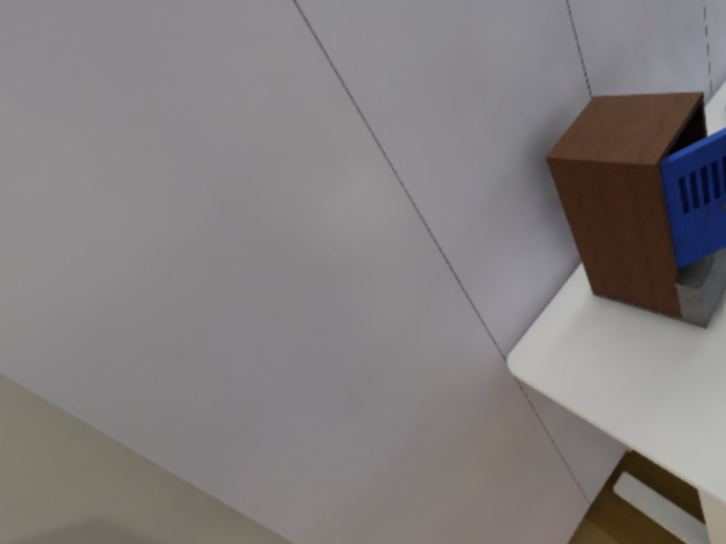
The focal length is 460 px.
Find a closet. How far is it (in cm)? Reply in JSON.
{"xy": [681, 210], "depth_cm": 60.7}
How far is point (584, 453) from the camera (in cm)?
113.2
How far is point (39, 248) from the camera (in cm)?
39.4
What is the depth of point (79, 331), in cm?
42.5
